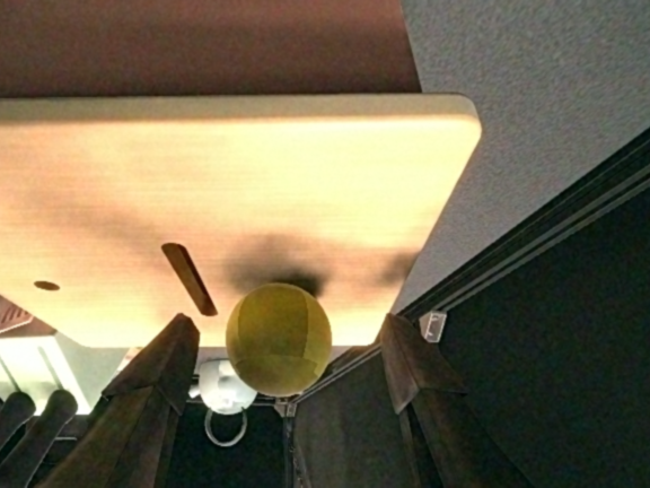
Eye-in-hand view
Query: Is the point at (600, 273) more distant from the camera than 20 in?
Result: no
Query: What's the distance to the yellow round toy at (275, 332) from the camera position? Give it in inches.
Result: 4.4 in
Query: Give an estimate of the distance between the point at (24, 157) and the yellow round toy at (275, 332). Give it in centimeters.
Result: 7.4 cm
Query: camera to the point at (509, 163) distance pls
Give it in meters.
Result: 0.256 m
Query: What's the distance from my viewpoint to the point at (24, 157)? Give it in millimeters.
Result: 80 mm
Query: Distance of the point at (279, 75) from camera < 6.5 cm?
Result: no
